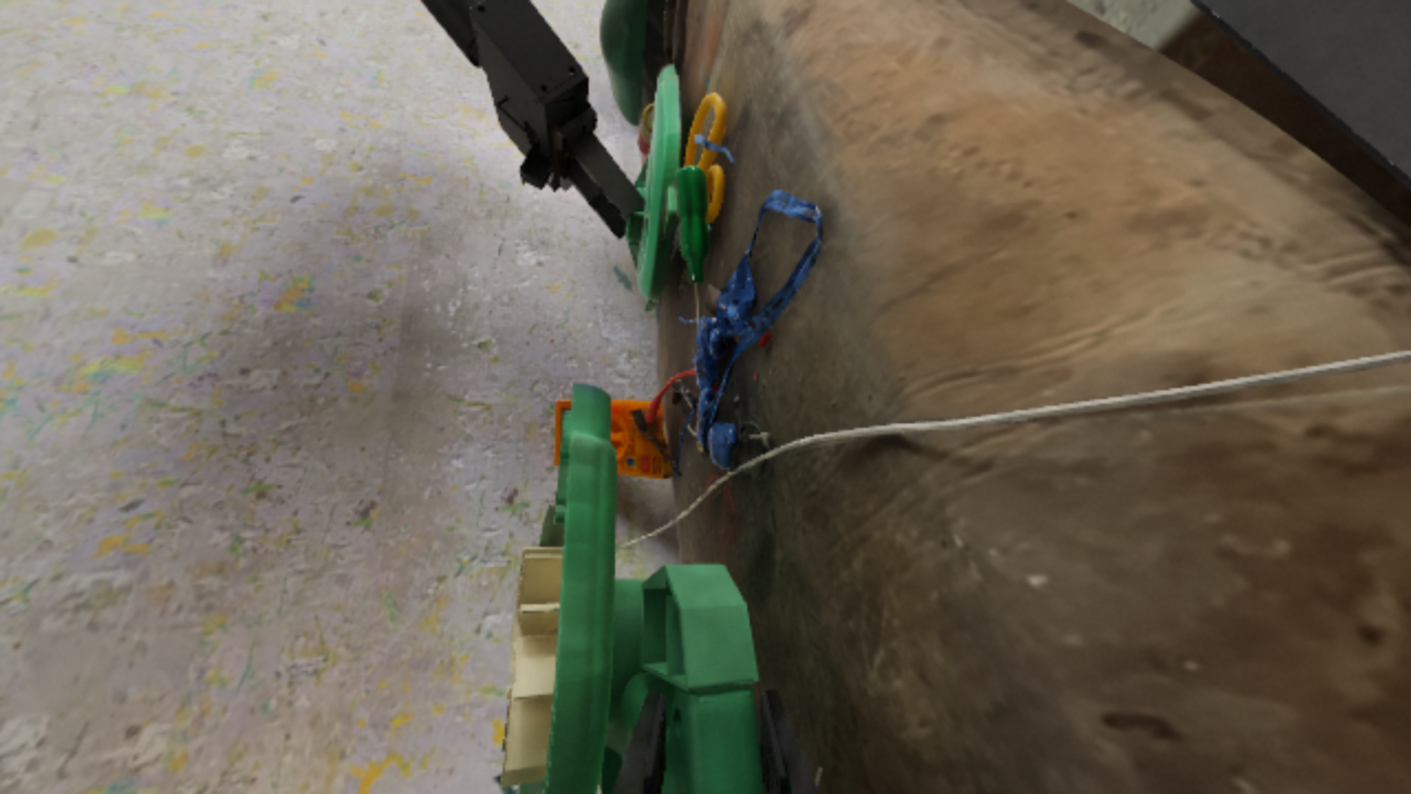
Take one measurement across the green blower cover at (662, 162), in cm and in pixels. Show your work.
Actual size ≈ 19.1 cm
Endpoints: (639, 290), (678, 77)
Size in the image = √((678 - 639)² + (290 - 77)²) = 217 px
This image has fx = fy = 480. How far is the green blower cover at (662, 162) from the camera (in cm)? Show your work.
Depth = focal length · actual size / size in the image = 480 · 19.1 / 217 = 42.2 cm
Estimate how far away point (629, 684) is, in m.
0.218
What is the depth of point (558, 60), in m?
0.369
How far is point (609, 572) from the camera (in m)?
0.193
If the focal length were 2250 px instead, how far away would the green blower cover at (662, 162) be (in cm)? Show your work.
Depth = focal length · actual size / size in the image = 2250 · 19.1 / 217 = 198.0 cm
